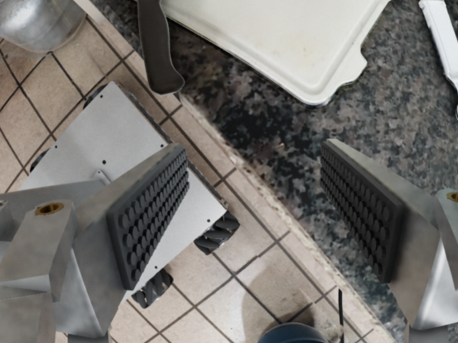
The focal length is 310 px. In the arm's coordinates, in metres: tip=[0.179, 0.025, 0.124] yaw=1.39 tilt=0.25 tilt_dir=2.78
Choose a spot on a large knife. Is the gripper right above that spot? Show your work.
Large knife: pixel (157, 82)
Spot straight below the gripper: (245, 162)
Offset right in the image ≈ -0.080 m
Offset up in the image ≈ 0.078 m
Image right, in the arm's axes = (cos(yaw), sin(yaw)) = (cos(1.39), sin(1.39)) = (0.180, 0.984)
Image up, in the arm's axes = (-sin(yaw), cos(yaw)) = (-0.984, 0.180)
Move = offset right * image right + offset up * image up = -0.080 * (0.180, 0.984) + 0.078 * (-0.984, 0.180) = (-0.091, -0.065) m
New position = tip + move = (0.179, 0.025) + (-0.091, -0.065) = (0.088, -0.040) m
Length of the move = sqrt((-0.091)^2 + (-0.065)^2) = 0.112 m
Lined up (within 0.02 m)? 0.112 >= 0.02, so no
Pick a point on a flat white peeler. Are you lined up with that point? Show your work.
Flat white peeler: pixel (434, 22)
Spot straight below the gripper: (245, 162)
Offset right in the image ≈ 0.225 m
Offset up in the image ≈ 0.166 m
Image right, in the arm's axes = (cos(yaw), sin(yaw)) = (cos(1.39), sin(1.39)) = (0.180, 0.984)
Image up, in the arm's axes = (-sin(yaw), cos(yaw)) = (-0.984, 0.180)
Move = offset right * image right + offset up * image up = 0.225 * (0.180, 0.984) + 0.166 * (-0.984, 0.180) = (-0.123, 0.251) m
New position = tip + move = (0.179, 0.025) + (-0.123, 0.251) = (0.056, 0.276) m
Length of the move = sqrt((-0.123)^2 + 0.251^2) = 0.280 m
Lined up (within 0.02 m)? 0.280 >= 0.02, so no
